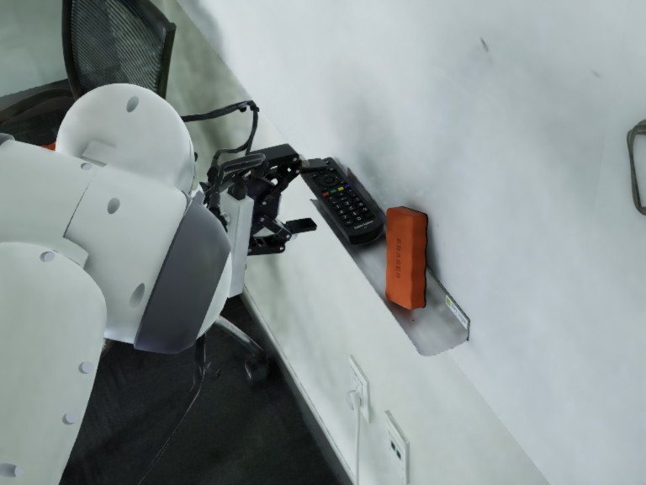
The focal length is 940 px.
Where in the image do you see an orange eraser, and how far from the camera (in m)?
[407, 258], 1.063 m

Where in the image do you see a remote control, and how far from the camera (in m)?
(354,208), 1.201 m

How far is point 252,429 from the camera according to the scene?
214.2 cm

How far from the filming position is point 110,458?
210.6 centimetres

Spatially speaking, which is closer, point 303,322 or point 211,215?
point 211,215

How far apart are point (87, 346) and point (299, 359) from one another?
1.524 meters

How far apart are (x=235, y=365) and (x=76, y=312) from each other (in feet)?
5.852

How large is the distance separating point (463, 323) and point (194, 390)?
481mm

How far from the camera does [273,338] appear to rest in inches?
87.58

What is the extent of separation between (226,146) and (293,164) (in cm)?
89.6

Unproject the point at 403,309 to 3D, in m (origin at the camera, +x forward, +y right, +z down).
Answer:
(1.104, 0.094, 0.078)

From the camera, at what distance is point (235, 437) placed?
2128 mm

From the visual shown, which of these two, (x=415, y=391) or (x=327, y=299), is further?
(x=327, y=299)

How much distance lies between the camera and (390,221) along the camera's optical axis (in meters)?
1.083

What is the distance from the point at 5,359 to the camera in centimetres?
50.3

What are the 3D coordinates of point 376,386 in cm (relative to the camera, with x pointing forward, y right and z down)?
(156.1, 8.8, 23.7)

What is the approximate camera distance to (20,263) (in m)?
0.523

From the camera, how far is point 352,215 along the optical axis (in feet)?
3.910

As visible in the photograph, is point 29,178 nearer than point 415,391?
Yes
